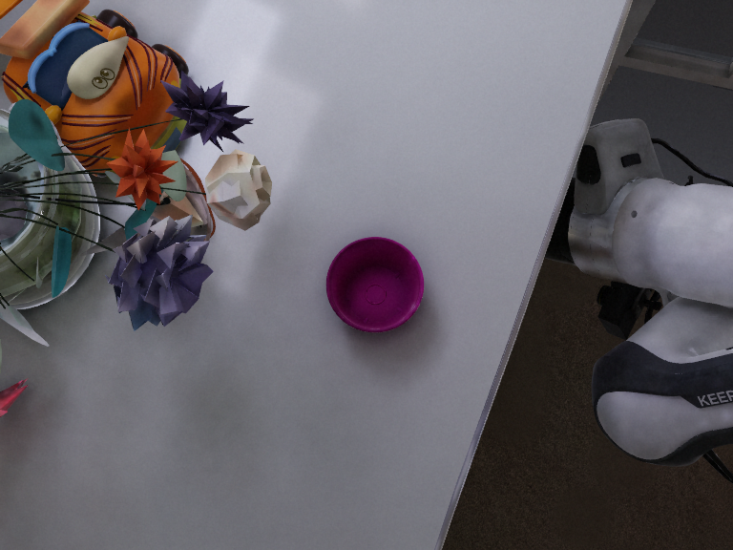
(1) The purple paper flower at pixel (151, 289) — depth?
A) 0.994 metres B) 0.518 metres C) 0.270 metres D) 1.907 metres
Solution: B
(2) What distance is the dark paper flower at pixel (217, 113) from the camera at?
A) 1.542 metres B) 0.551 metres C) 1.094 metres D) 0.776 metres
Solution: B
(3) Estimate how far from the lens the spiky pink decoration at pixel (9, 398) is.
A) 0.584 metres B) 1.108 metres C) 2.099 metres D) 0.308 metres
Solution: A
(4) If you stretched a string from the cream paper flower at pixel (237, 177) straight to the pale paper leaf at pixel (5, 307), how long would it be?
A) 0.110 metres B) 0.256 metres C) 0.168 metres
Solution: C
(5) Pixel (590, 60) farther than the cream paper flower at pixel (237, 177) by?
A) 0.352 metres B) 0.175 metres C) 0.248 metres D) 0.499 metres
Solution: B
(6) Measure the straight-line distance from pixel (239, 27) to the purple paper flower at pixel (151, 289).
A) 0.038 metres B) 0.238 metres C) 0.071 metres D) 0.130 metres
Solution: B
